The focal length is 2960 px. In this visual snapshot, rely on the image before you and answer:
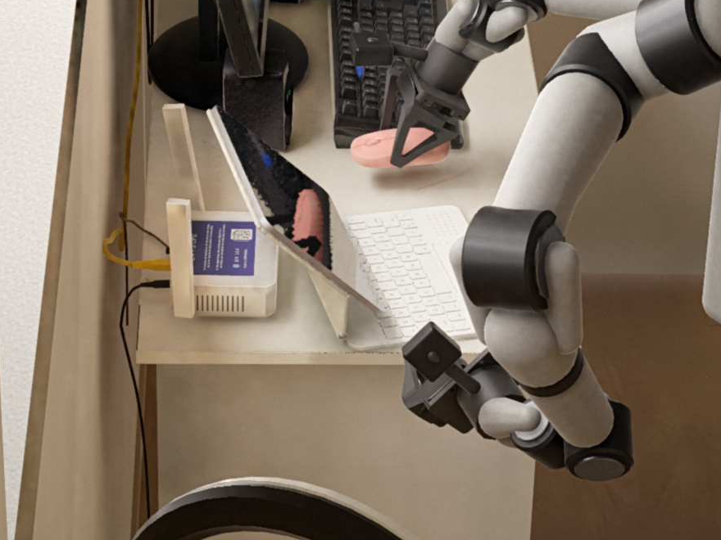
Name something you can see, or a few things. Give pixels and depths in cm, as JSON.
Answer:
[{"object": "pink mouse", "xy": [365, 150], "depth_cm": 327.2}, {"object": "white router", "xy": [213, 264], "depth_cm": 307.7}, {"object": "tablet", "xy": [287, 213], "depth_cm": 300.3}]

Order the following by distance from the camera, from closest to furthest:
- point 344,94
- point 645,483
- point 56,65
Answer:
point 56,65, point 344,94, point 645,483

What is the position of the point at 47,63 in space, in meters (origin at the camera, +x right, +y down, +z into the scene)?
(-0.286, -0.189, 2.699)

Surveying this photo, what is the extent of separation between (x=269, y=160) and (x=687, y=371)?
1.439 m

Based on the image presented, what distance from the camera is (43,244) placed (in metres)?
2.432

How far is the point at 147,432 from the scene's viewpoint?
4235 millimetres

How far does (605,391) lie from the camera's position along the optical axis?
435.1cm

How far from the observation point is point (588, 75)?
103.46 inches

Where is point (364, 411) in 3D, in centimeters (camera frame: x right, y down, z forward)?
(0.4, 14.9, 310.3)

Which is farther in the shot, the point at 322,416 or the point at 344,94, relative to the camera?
the point at 344,94

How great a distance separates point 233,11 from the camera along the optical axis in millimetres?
3258

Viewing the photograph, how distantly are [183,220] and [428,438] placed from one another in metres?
0.372

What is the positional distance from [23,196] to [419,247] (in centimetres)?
77.0

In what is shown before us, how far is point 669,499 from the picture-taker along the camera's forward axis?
4127 millimetres

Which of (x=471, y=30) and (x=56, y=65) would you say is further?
(x=471, y=30)

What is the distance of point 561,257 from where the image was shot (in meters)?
2.503

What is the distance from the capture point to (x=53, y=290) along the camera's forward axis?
9.722 feet
